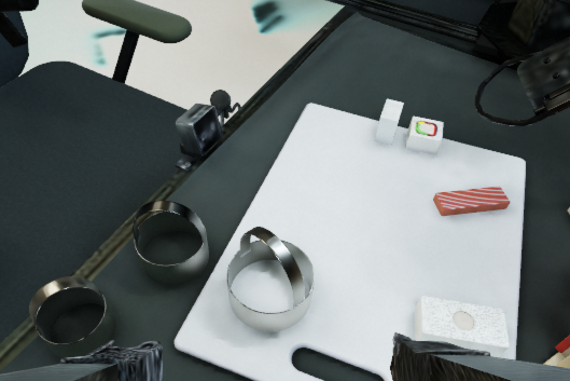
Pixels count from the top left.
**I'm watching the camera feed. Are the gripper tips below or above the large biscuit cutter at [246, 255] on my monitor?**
The gripper tips appear below the large biscuit cutter at [246, 255] in the image.

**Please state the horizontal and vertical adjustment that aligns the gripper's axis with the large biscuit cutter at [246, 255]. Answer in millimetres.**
Shift 29 millimetres to the left and 65 millimetres down.

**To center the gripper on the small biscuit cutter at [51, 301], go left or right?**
For the small biscuit cutter at [51, 301], it's left.

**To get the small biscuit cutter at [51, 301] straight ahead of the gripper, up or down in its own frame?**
In the gripper frame, pointing straight at the small biscuit cutter at [51, 301] requires the gripper to move down.

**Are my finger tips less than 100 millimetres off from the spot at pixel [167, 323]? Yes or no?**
no

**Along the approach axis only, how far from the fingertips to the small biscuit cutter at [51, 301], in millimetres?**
238 millimetres in the pointing direction.

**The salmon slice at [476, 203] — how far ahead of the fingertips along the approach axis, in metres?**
The salmon slice at [476, 203]: 0.350 metres.

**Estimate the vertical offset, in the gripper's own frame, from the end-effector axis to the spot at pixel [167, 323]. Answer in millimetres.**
The up/down move of the end effector in its own frame that lines it up with the spot at pixel [167, 323] is 118 millimetres down.

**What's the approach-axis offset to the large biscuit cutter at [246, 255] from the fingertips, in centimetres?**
About 28.0 centimetres, forward only.

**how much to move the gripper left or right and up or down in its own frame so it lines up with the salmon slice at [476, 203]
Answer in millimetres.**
In the gripper frame, pointing the fingers straight at the salmon slice at [476, 203] calls for a shift of 207 millimetres to the right and 31 millimetres down.

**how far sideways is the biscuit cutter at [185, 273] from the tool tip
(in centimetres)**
Probably 8.4 centimetres to the left.

